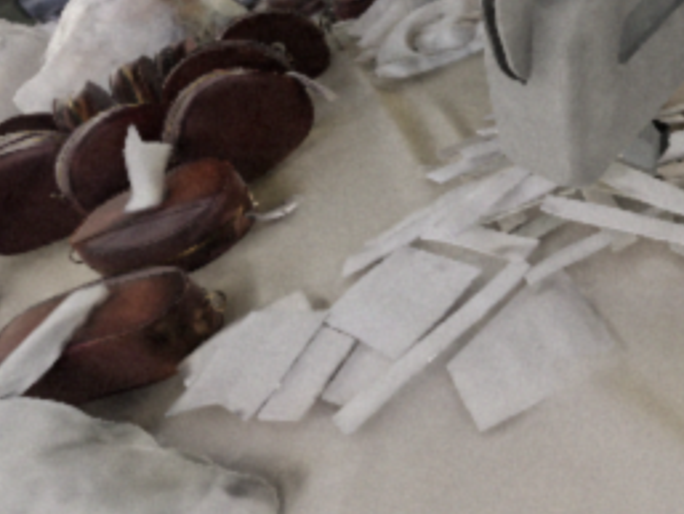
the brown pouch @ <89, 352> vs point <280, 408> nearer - Point <280, 408>.
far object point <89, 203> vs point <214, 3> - Point <214, 3>.
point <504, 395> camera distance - 17.7 inches.
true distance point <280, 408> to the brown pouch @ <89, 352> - 8.8 inches.
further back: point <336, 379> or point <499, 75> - Point <336, 379>.
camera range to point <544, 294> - 20.1 inches.
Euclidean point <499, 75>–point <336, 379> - 17.1 inches.
